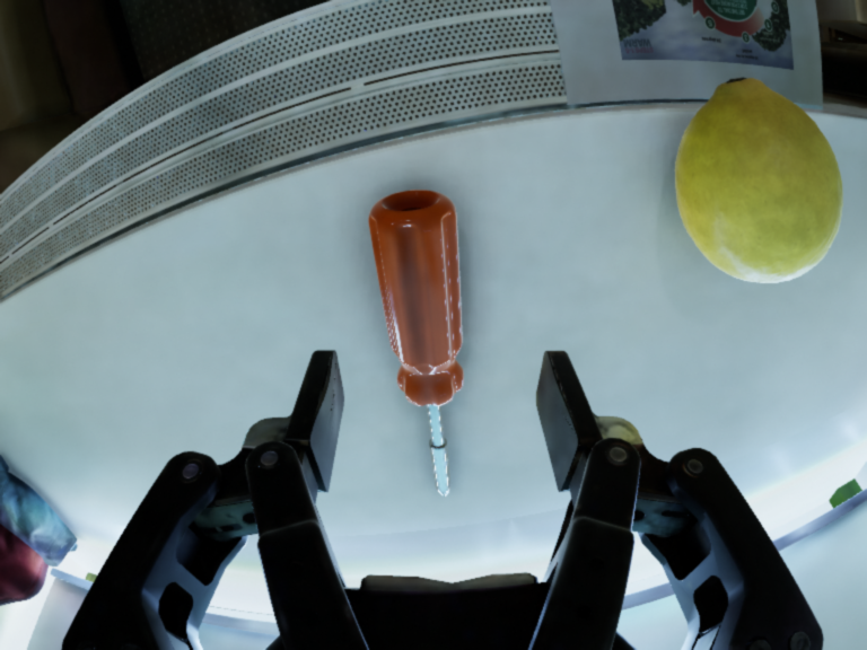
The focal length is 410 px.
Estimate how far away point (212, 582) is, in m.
0.074
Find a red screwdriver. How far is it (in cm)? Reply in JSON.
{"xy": [421, 249], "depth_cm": 12.7}
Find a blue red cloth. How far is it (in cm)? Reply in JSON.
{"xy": [40, 534], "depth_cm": 28.5}
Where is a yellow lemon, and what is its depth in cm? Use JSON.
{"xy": [782, 216], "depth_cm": 8.9}
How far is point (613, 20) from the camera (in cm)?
23.5
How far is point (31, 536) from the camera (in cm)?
27.3
